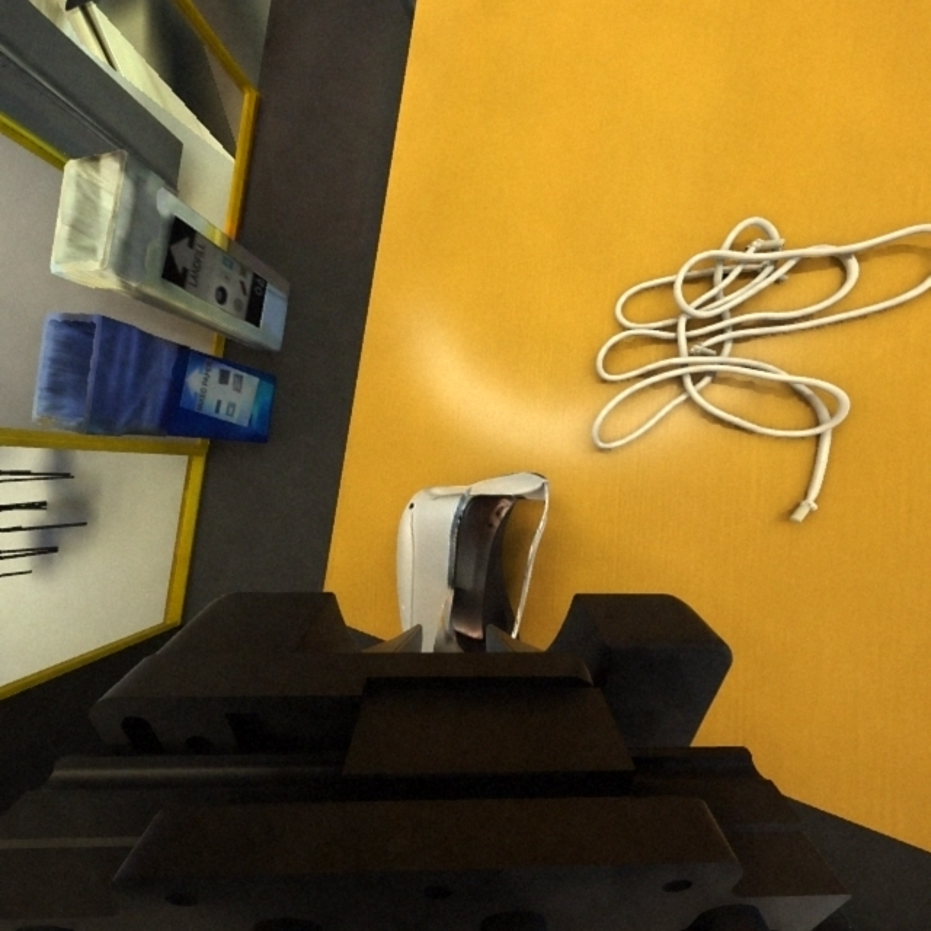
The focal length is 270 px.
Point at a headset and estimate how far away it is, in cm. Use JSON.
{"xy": [435, 578], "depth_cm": 23.0}
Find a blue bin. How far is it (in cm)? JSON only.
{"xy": [166, 386], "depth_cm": 115.7}
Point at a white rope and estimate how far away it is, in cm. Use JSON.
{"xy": [826, 249], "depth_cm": 23.9}
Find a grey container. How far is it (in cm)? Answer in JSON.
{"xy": [127, 229], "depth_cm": 98.0}
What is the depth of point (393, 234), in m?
0.38
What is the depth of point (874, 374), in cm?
24.2
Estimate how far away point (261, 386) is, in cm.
161.6
